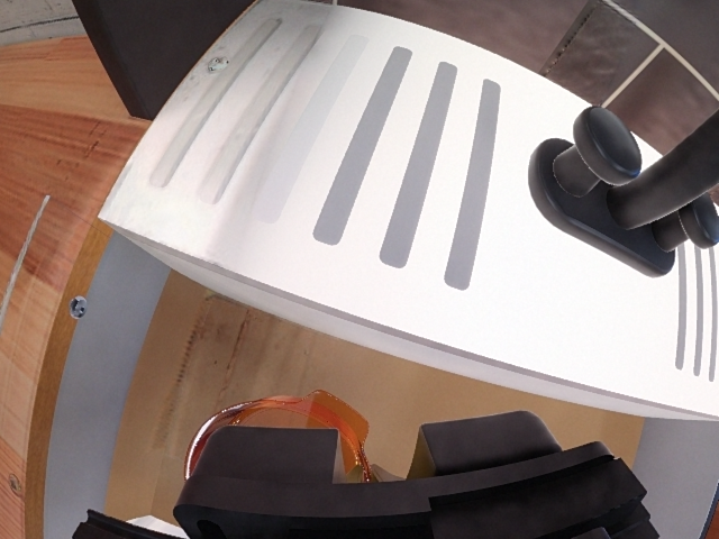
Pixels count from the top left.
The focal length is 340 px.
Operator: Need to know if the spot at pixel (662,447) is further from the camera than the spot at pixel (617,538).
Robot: Yes.
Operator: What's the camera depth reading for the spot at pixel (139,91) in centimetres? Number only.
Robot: 7.8
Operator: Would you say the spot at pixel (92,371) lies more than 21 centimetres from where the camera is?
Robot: No.
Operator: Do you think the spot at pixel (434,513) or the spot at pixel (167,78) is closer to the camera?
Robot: spot at pixel (434,513)
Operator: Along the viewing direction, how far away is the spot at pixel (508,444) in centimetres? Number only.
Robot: 3.9
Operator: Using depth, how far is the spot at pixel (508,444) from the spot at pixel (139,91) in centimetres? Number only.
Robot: 12.4
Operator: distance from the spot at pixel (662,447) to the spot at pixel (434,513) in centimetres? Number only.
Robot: 24.9
